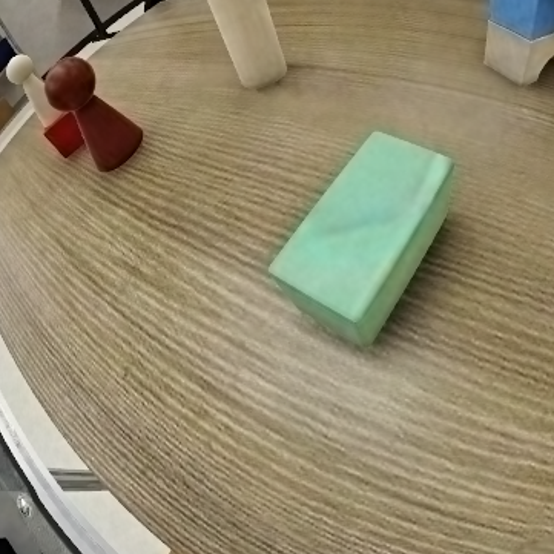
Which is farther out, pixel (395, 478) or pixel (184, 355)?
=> pixel (184, 355)
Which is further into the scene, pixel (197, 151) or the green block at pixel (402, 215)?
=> pixel (197, 151)
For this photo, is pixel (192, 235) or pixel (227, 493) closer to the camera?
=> pixel (227, 493)
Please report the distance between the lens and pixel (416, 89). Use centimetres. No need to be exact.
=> ~15 centimetres
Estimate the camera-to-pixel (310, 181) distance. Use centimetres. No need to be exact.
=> ~14 centimetres
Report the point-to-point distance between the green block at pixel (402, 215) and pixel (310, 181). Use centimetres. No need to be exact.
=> ~6 centimetres
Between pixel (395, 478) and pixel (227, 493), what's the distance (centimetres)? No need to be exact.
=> ~5 centimetres
